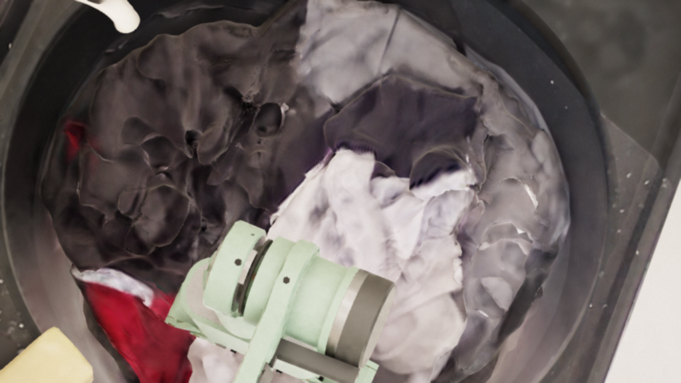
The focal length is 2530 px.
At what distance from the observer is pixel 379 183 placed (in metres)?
1.96

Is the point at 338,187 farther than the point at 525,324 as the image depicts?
No

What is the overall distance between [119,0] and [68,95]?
13.12 inches

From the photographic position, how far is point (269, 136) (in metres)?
2.02

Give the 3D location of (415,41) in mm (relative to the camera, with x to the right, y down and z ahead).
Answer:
(62, -123, 2071)

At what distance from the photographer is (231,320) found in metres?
1.56

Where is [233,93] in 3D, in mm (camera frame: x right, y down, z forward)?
(-86, -78, 2023)

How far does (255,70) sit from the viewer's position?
202.0 centimetres

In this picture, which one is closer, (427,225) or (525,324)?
(427,225)

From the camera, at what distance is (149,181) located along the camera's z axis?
198.2 centimetres

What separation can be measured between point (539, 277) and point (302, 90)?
0.801 ft

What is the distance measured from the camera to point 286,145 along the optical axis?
2.01 meters

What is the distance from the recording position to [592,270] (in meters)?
1.95

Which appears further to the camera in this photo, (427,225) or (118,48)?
(118,48)

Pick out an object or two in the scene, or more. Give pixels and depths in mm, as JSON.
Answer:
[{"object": "crumpled dark purple garment", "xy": [435, 147], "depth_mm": 1976}]

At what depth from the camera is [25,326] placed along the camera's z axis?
189.4 centimetres

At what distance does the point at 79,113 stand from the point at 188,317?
287 millimetres

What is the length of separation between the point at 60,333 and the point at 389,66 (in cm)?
37.3
